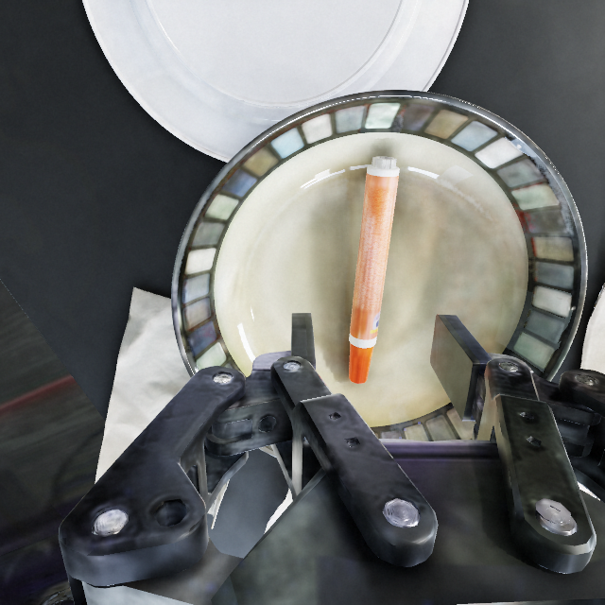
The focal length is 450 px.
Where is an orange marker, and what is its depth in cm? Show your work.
Pixel: (371, 292)
Edges: (361, 347), (385, 155)
Apparent span = √((385 - 361)² + (347 - 155)²) = 193 px
Actual span ≈ 10.5 cm
Distance from the camera = focal length · actual span / apparent span = 450 · 10.5 / 193 = 24.5 cm
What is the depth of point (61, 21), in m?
0.226
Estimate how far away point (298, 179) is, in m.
0.234
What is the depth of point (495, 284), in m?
0.257
